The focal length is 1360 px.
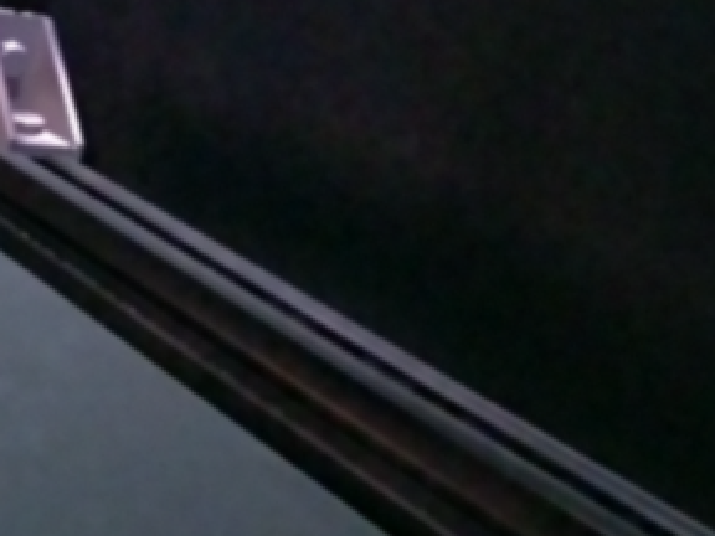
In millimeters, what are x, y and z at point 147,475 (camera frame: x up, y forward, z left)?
(-30, 199, 31)

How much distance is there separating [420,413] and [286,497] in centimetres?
2.4

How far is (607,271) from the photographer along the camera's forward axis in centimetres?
20.6

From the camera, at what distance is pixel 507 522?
187mm

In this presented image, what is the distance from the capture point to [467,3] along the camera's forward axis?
224 mm

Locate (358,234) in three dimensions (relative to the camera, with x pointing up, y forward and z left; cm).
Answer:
(0.6, 24.5, 0.0)

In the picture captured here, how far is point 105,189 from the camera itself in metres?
0.276

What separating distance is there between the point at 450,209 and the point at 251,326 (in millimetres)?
38

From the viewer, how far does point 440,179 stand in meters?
0.228

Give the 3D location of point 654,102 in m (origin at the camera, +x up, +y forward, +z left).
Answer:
(0.024, 0.200, -0.042)

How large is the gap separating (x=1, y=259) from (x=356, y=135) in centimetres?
8.3

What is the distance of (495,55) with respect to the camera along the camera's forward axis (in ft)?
0.722

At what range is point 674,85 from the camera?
0.650ft

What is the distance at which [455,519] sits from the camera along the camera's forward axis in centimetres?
20.0

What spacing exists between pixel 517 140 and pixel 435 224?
0.021 m

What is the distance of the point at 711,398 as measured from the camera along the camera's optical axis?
196 millimetres
